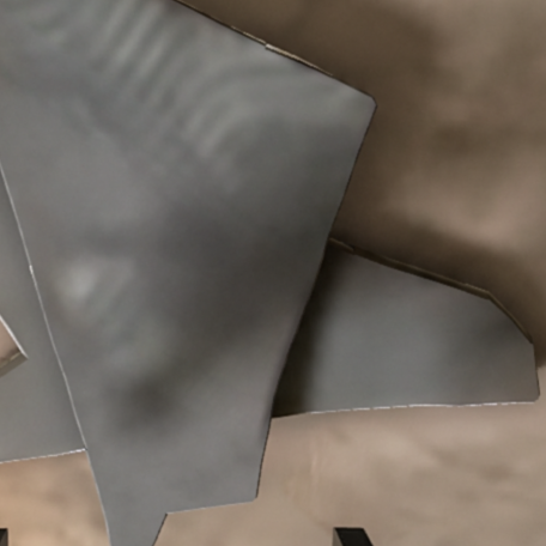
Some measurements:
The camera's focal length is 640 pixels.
Judging by eye, the surface at (529, 25) is 22.4 cm from the camera.
Measured from the camera, the surface at (405, 110) is 22.4 cm away.
Judging by eye, the surface at (1, 377) is 20.8 cm from the camera.
The Euclidean distance from the surface at (1, 377) to the surface at (529, 25) measures 21.1 cm.
Along the camera's viewing axis, the surface at (168, 119) is 17.3 cm out.
